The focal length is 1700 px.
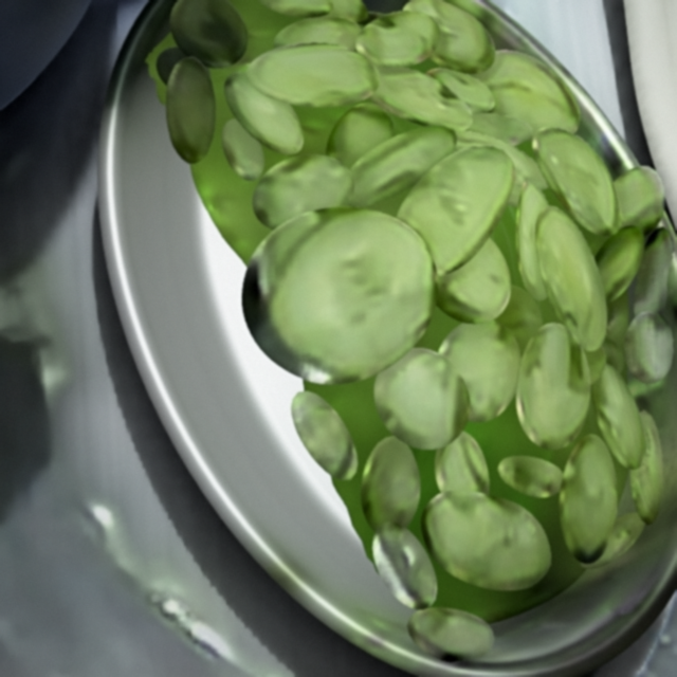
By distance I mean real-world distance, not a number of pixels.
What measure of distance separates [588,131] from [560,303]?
0.226ft

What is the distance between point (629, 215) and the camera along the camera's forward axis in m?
0.422

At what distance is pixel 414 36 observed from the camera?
1.383 ft

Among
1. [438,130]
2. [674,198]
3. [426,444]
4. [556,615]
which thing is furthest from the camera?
[674,198]

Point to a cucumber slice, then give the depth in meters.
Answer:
(427, 414), 0.360 meters

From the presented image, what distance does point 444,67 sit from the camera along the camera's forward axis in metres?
0.423

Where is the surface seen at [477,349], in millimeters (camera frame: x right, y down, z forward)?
(30, 2, 366)

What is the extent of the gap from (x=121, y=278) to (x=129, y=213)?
19mm

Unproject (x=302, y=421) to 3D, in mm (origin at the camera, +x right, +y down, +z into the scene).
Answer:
(-8, 18, 368)

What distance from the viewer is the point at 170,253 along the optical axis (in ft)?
1.446

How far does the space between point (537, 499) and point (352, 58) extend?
11.3 cm

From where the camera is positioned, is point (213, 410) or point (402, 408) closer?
point (402, 408)

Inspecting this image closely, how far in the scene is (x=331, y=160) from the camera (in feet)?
1.246

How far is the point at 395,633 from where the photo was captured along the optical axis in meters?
0.398

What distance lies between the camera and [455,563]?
378 mm

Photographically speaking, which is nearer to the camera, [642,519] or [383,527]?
[383,527]

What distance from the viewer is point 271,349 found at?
0.366 m

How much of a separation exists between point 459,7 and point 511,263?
0.083m
